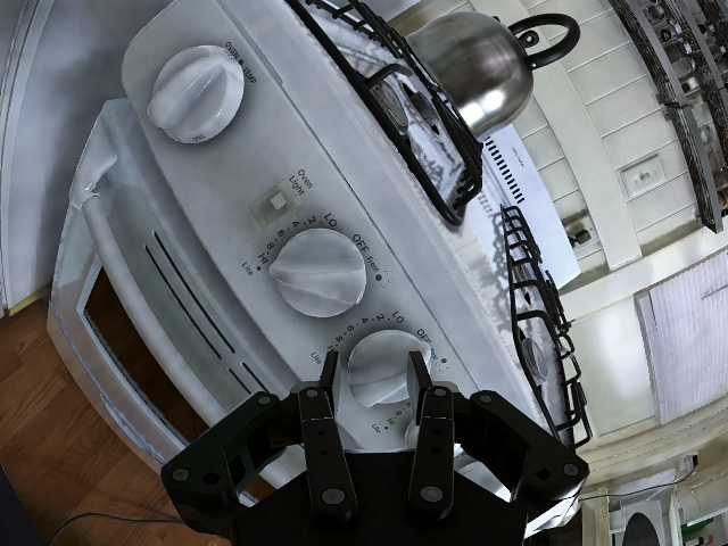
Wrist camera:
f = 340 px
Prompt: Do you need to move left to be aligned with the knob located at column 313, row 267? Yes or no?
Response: yes

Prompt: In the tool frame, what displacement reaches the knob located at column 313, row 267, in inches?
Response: You'd move 1.2 inches to the left, 2.0 inches up and 0.5 inches forward.

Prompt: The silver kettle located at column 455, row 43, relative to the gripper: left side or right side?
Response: Right, no doubt.

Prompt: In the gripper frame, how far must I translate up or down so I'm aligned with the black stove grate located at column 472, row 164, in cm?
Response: For the arm to point straight at the black stove grate located at column 472, row 164, its up/down shift in the gripper's own frame is 11.1 centimeters up.

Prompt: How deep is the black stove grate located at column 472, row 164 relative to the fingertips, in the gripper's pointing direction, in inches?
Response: About 3.9 inches, forward only.

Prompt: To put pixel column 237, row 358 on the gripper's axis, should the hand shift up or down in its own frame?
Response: In the gripper's frame, pointing straight at pixel column 237, row 358 requires the gripper to move down.

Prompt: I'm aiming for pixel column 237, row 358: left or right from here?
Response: Left, judging by the image.

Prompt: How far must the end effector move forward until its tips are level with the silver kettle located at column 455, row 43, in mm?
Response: Approx. 237 millimeters.

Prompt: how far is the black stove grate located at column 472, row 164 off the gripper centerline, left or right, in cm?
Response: Around 7.8 centimeters to the right.

